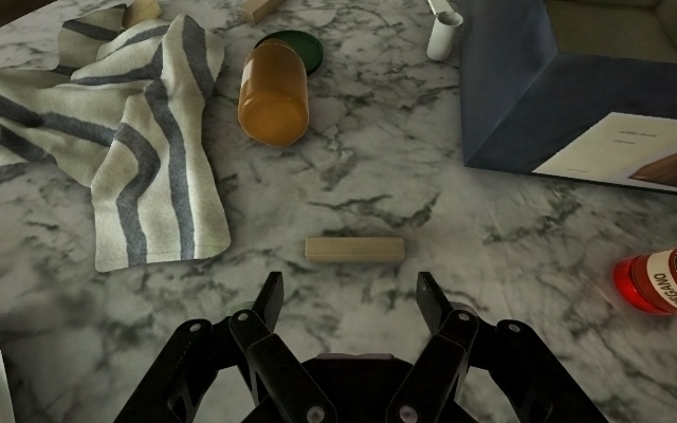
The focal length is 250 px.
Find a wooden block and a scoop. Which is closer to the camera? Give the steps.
Wooden block: pixel (361, 252), depth ≈ 18.8 cm
Scoop: pixel (445, 16), depth ≈ 28.4 cm
Compare the depths: 18.8 < 28.4
Closer: wooden block
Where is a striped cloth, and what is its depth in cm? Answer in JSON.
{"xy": [146, 116], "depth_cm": 23.0}
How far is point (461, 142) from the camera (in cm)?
25.8
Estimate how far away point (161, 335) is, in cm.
18.8
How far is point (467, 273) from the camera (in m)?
0.206
